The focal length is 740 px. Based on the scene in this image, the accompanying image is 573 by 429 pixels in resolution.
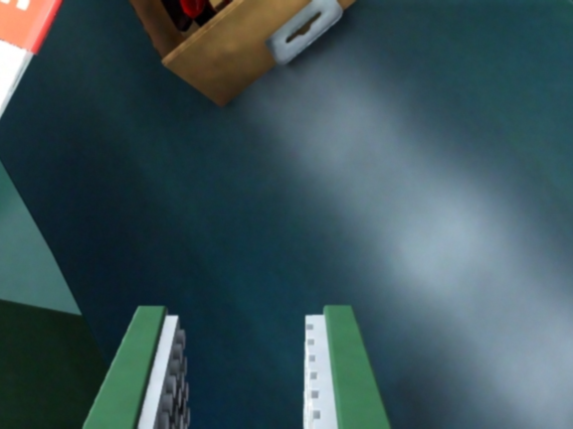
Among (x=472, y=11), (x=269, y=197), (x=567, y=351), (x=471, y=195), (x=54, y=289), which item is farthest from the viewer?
(x=54, y=289)

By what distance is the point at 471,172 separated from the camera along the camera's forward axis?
40.4cm

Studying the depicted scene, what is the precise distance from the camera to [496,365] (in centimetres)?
37.2

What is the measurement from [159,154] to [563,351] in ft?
0.94

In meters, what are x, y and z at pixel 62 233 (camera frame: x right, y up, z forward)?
(-0.161, -0.014, 0.529)

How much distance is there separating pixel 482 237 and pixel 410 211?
0.143 ft

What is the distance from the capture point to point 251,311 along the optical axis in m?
0.44

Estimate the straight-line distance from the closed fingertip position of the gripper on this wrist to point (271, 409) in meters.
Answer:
0.31

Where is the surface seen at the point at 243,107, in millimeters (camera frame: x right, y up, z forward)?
(-28, 70, 485)

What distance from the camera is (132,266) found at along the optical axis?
1.614 feet

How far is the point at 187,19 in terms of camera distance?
0.46m

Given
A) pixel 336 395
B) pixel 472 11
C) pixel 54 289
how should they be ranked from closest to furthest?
pixel 336 395 → pixel 472 11 → pixel 54 289

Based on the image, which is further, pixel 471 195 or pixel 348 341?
pixel 471 195

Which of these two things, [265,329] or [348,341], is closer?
[348,341]

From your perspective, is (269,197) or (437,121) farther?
(269,197)

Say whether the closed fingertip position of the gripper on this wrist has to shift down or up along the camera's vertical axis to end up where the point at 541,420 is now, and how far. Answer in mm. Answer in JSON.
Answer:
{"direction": "down", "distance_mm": 72}

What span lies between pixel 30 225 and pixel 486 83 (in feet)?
4.62

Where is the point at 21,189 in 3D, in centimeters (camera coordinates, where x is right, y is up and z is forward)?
(-20.2, 1.9, 56.0)

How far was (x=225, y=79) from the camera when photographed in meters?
0.47

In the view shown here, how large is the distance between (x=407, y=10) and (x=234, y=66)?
111mm

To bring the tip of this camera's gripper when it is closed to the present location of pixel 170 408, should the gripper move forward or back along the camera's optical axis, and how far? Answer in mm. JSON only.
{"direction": "back", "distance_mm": 19}

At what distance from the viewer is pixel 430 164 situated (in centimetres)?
41.6

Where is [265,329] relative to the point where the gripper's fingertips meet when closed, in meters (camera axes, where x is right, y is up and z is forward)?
(-0.006, -0.041, 0.314)

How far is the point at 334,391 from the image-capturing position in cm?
10.0

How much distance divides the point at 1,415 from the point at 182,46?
28.5 cm

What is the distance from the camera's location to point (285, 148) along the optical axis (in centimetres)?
46.2
